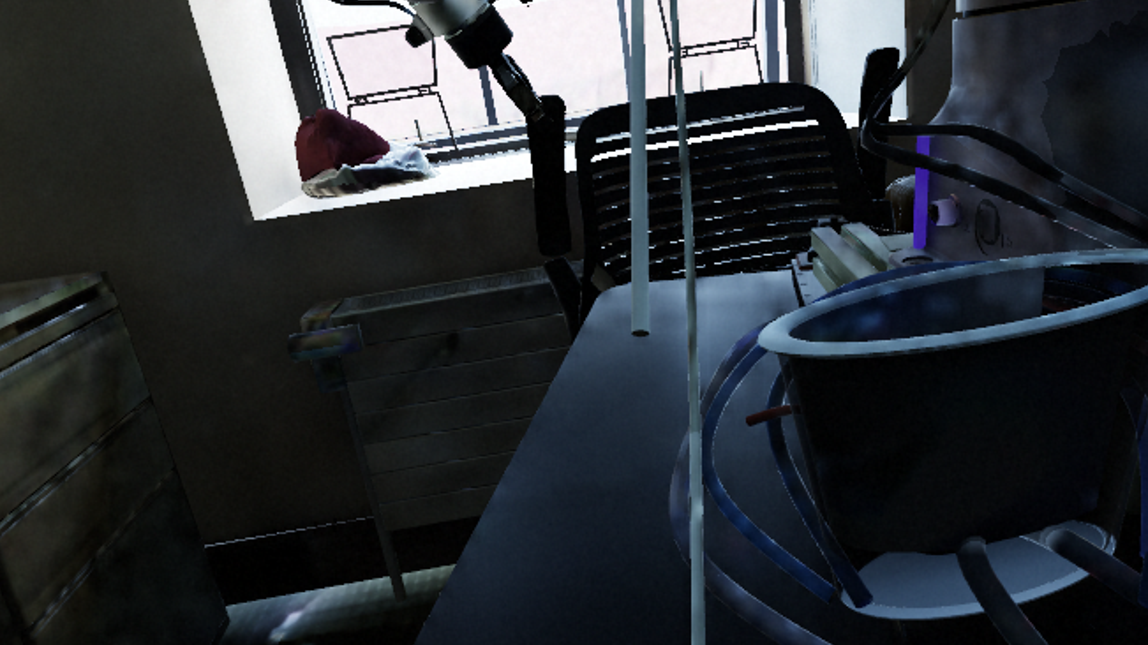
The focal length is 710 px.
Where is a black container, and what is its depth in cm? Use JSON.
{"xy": [935, 455], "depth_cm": 19.3}
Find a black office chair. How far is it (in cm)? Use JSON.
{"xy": [856, 196], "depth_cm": 112.6}
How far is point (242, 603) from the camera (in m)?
1.456
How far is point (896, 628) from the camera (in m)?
0.221
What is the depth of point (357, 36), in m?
1.657
